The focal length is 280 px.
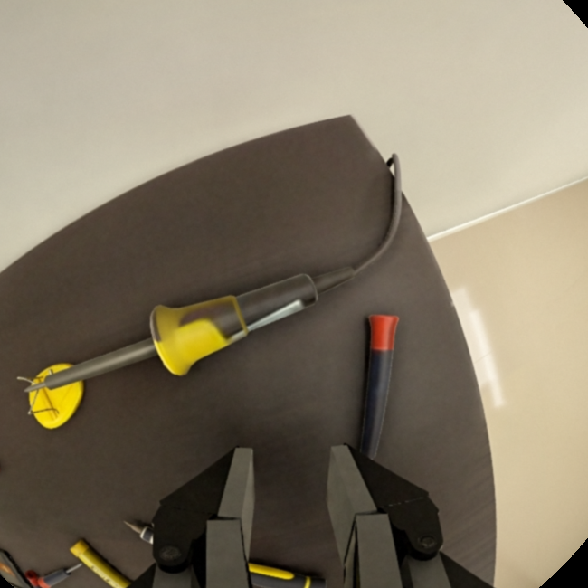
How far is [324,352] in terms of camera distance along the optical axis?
148 mm

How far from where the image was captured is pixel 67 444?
130 millimetres

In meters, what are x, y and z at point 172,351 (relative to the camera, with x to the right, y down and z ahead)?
(-0.054, 0.026, 0.113)

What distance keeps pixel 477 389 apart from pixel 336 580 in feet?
0.54

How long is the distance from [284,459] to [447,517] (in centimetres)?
13.0

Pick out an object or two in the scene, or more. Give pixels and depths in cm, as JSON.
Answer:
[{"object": "soldering iron", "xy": [186, 345], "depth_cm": 11.7}, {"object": "red capped screwdriver", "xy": [387, 324], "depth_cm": 13.6}, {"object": "grey cord", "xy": [385, 244], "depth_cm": 15.2}]

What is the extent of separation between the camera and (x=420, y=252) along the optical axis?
0.524 feet

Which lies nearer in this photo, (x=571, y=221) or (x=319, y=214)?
(x=319, y=214)

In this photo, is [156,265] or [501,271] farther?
[501,271]

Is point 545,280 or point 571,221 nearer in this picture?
point 545,280

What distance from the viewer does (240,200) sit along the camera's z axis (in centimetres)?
16.3

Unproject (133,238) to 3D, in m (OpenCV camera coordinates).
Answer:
(-0.105, -0.036, 0.157)

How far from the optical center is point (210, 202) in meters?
0.16

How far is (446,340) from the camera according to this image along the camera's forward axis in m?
0.15

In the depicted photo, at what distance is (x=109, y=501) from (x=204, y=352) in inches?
5.75

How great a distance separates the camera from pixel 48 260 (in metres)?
0.15

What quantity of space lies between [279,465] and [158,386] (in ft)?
0.27

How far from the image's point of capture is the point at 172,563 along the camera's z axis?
0.111ft
